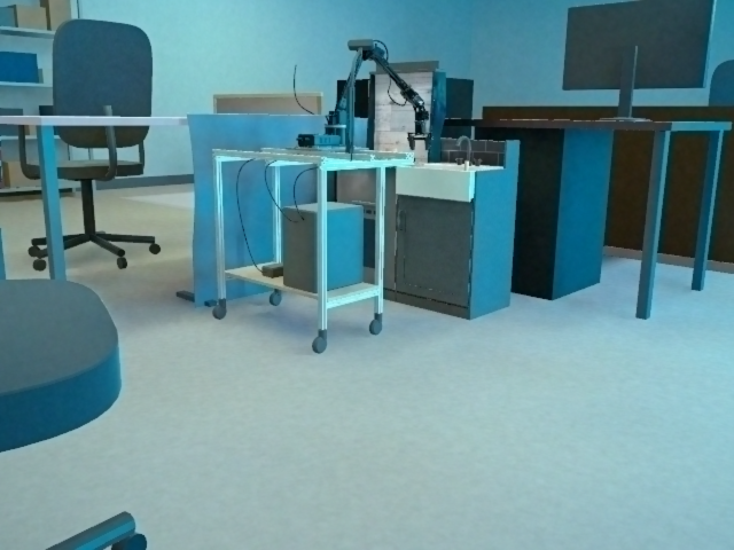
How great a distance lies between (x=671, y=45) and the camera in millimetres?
2737

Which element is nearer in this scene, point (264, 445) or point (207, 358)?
point (264, 445)

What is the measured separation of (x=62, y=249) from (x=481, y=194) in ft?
4.739

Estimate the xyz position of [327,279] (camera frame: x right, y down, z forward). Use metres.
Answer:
(-0.125, 0.013, 2.185)

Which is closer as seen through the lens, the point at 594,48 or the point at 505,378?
the point at 505,378

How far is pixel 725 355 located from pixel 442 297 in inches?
37.54

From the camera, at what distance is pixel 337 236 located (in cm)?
218.9

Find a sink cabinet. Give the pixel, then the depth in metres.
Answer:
(447,260), 2.531 metres

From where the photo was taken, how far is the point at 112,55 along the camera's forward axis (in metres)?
3.088

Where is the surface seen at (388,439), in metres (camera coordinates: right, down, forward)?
(0.048, 0.376, 1.574)

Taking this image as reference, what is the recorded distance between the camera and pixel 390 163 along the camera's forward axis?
7.340ft

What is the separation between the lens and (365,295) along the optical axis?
7.382ft

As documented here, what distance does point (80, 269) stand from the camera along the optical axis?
3.235m

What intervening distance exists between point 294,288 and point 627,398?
1051 mm

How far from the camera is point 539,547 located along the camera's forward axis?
1.185 meters

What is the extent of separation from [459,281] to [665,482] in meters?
1.211

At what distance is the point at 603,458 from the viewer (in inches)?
58.91
